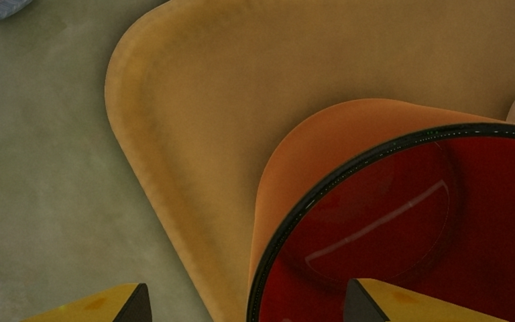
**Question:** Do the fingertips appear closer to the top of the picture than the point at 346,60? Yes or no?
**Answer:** No

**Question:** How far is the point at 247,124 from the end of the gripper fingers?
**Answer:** 3.2 in

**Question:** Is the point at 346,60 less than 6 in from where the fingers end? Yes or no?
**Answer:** Yes

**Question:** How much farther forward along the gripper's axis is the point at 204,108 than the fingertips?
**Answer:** 3.3 in

